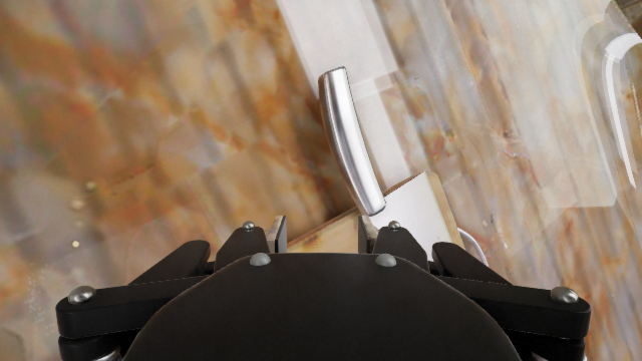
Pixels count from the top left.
At what distance from the camera does pixel x=386, y=55 appear? Give it in cm. A rough figure will do.
Approximately 36 cm
Of pixel x=351, y=176 and pixel x=180, y=302, which sits deeper in the scene?
Pixel x=351, y=176
Which of pixel x=487, y=23 and pixel x=144, y=305 is at the greater distance from the camera?
Pixel x=487, y=23
Is distance camera to pixel x=413, y=160 smaller than 20 cm? (Y/N)
N
